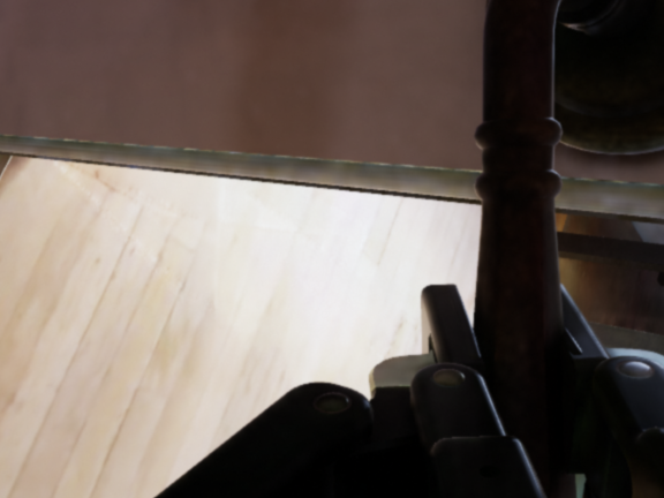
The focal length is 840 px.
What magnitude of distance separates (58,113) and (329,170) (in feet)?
0.472

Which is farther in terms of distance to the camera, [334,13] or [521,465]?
[334,13]

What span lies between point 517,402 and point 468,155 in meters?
0.091

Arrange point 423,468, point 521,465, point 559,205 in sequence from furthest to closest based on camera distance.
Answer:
1. point 559,205
2. point 423,468
3. point 521,465

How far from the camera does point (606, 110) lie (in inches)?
7.25

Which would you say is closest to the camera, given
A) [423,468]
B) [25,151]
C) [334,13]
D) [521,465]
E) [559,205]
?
[521,465]

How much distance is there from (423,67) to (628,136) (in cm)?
6.3

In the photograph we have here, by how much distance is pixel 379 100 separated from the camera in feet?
0.770

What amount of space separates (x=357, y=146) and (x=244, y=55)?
0.055 metres

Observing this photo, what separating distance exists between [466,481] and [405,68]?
0.494 feet

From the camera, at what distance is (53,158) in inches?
14.39

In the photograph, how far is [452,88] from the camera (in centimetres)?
21.9

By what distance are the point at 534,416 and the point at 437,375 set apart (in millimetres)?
23

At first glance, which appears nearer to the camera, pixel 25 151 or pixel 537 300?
pixel 537 300

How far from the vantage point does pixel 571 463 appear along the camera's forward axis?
0.142 m

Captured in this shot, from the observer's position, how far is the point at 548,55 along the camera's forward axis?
144mm

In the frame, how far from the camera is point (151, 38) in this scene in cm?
29.7

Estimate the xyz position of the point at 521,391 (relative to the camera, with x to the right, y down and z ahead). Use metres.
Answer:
(0.032, 0.024, 0.143)

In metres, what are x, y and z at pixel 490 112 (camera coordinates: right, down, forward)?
(0.028, -0.024, 0.146)

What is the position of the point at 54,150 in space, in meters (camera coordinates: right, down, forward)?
(-0.116, -0.041, 0.350)

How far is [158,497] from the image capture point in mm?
104

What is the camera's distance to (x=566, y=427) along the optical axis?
14.4cm
